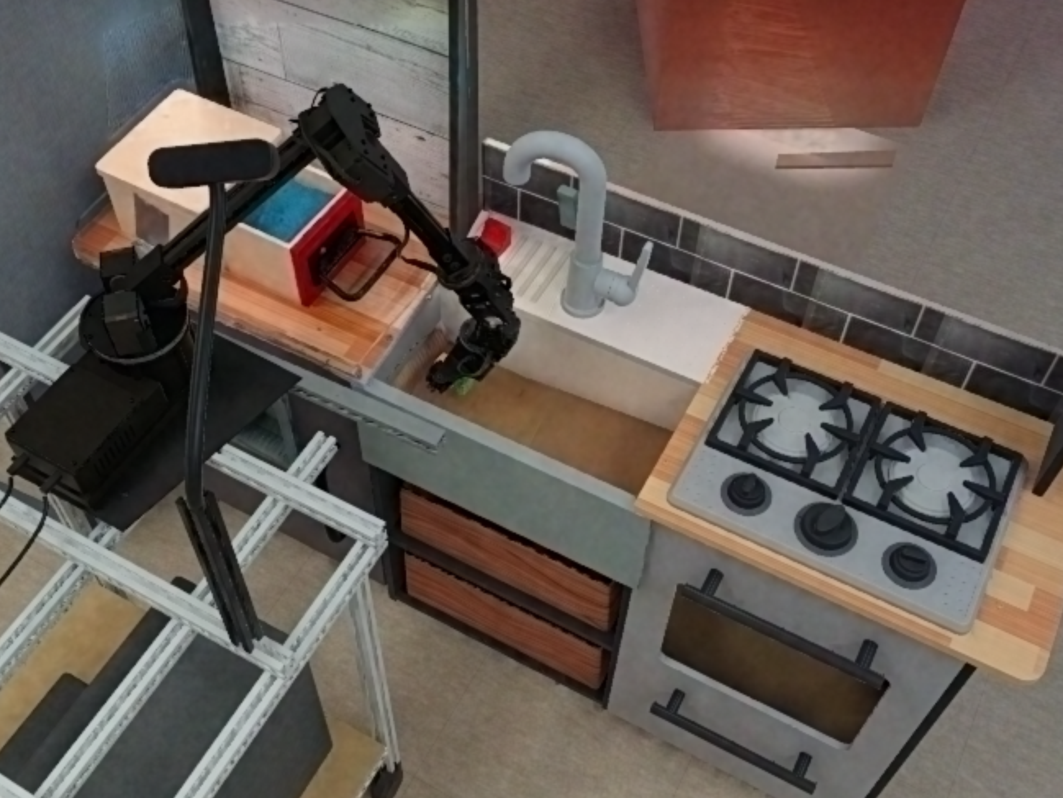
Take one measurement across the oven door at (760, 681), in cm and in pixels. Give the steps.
Physical size: about 31.0 cm
Edge pixels: (626, 620), (902, 745)
Size in pixels = sqrt((902 - 626)^2 + (745 - 620)^2) = 303 px
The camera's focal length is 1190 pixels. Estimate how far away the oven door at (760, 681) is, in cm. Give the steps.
Distance = focal length * physical size / size in pixels = 1190 * 31.0 / 303 = 121.7 cm
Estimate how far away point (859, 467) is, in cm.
113.4
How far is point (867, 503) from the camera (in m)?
1.11
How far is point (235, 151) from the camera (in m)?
0.83
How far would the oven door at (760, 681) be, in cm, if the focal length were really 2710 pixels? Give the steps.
Distance = focal length * physical size / size in pixels = 2710 * 31.0 / 303 = 277.3 cm
